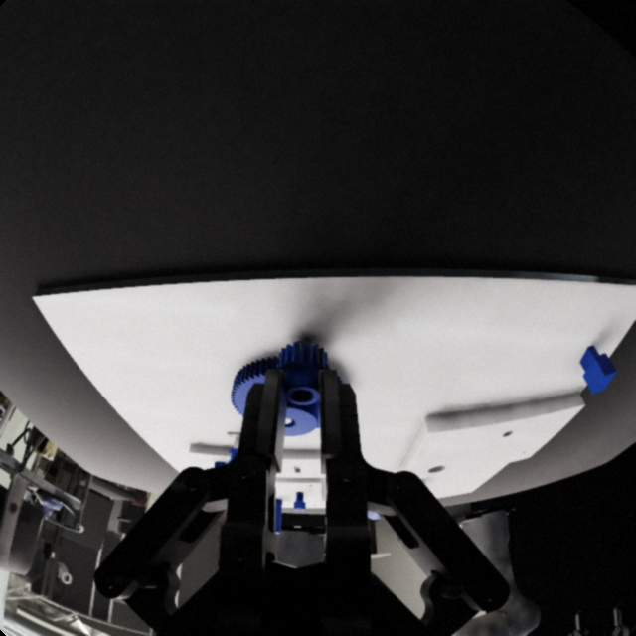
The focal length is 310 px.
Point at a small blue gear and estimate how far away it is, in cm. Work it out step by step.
Pixel: (295, 365)
Opposite edges: (303, 341), (303, 405)
Apparent span = 405 - 341 = 64 px
Actual span: about 2.7 cm
Depth = focal length * actual span / apparent span = 310 * 2.7 / 64 = 13.1 cm
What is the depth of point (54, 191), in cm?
9.0
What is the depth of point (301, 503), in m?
0.276
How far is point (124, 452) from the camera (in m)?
0.281
